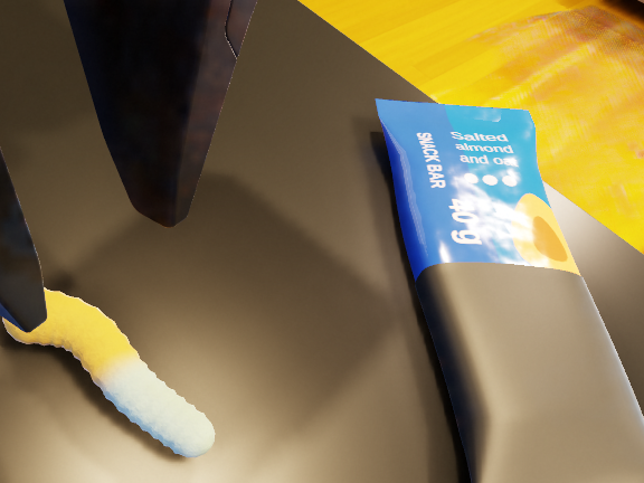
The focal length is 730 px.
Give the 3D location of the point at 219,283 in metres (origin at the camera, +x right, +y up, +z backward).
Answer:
(-0.024, -0.010, -0.176)

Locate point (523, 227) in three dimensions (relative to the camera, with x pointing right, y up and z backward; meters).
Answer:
(0.053, 0.004, -0.191)

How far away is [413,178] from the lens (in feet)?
0.64

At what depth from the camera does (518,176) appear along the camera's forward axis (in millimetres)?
202

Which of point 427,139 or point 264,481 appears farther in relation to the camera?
point 427,139

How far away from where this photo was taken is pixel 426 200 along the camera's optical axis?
0.626 ft

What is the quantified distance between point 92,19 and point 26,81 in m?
0.10

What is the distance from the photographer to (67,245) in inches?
6.82

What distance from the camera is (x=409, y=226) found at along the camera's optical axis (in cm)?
18.9

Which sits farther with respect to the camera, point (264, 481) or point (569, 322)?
point (569, 322)

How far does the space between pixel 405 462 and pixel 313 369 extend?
0.03 m

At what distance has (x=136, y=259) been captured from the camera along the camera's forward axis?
175mm

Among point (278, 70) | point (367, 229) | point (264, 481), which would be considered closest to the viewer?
point (264, 481)

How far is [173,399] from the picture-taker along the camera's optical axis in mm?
143

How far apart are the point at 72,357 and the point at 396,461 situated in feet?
0.23

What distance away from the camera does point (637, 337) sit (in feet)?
0.64

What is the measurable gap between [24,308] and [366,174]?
121 mm

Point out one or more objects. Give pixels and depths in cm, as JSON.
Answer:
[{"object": "snack packet", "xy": [529, 342], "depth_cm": 16.5}, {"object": "gummy worm", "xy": [140, 398], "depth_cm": 14.2}]
